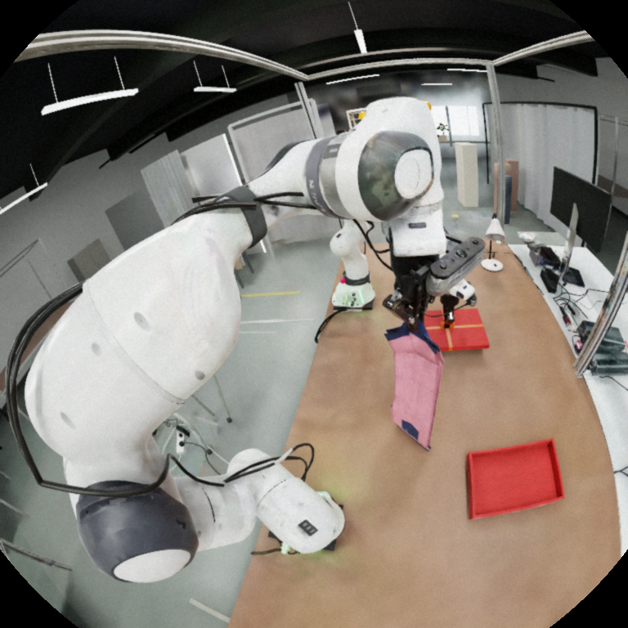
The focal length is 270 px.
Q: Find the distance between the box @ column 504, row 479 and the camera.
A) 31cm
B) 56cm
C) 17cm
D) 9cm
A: B
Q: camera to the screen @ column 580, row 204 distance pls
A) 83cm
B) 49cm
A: A
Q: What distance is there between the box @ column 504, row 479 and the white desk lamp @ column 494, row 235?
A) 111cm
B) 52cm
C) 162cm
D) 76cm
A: A
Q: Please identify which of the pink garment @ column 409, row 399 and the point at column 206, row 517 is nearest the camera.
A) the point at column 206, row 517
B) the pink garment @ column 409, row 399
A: A
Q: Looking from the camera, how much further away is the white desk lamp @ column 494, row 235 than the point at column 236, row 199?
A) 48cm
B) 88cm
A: B
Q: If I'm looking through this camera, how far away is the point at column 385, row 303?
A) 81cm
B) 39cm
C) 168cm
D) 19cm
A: B
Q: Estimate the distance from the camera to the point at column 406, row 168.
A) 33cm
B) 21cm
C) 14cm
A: B
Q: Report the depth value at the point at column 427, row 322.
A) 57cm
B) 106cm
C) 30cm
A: B
